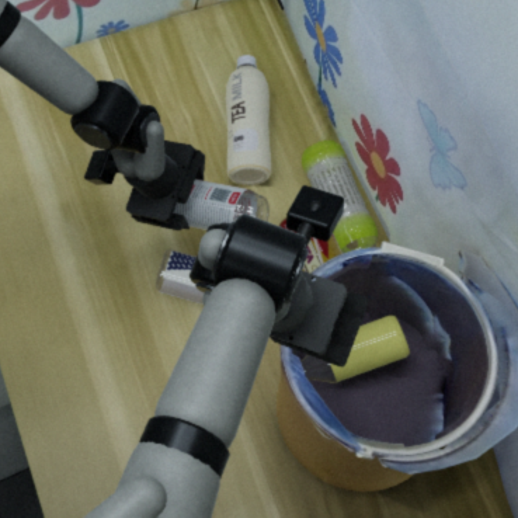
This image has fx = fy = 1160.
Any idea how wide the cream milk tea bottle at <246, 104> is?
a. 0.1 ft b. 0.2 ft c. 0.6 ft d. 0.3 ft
b
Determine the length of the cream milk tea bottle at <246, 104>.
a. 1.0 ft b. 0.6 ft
b
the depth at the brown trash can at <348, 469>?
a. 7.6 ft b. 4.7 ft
b
